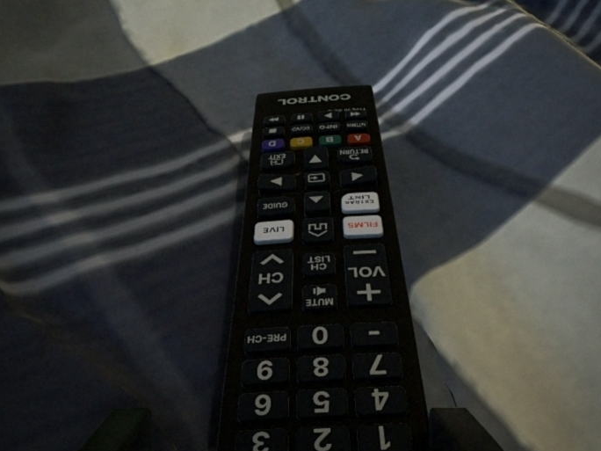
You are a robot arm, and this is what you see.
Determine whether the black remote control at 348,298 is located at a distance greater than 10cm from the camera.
Yes

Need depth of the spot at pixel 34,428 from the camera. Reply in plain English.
Roughly 13.2cm.

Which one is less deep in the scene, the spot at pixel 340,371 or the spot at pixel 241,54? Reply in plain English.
Closer: the spot at pixel 340,371

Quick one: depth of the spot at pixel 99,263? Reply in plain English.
17.4cm or so.

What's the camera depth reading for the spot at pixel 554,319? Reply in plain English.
18.7cm, roughly.

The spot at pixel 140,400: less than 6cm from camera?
No

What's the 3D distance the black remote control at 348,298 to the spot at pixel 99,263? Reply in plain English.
Just about 6.8cm.

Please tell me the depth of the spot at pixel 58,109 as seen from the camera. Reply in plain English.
It's 22.9cm away.

